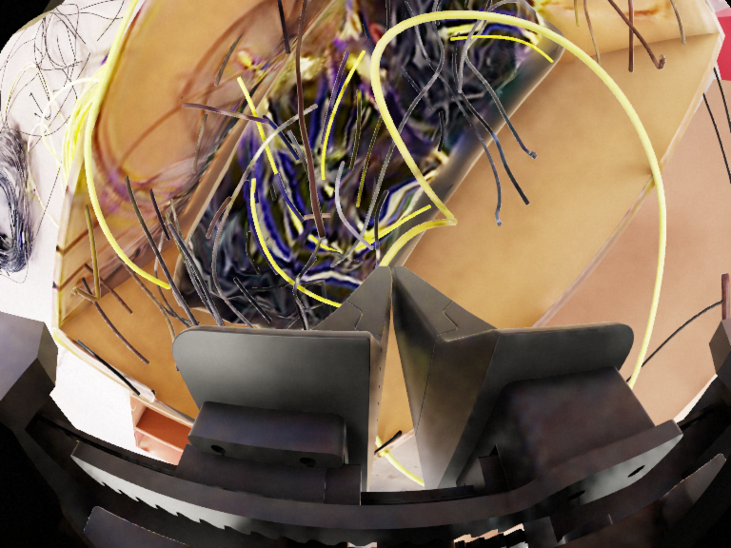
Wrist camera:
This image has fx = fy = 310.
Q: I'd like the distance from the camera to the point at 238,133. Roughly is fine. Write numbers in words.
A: Twenty-three centimetres
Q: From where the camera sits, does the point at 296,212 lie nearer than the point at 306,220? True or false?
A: True
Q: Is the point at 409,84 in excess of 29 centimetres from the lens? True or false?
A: False
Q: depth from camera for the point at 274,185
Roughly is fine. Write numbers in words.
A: Eighteen centimetres
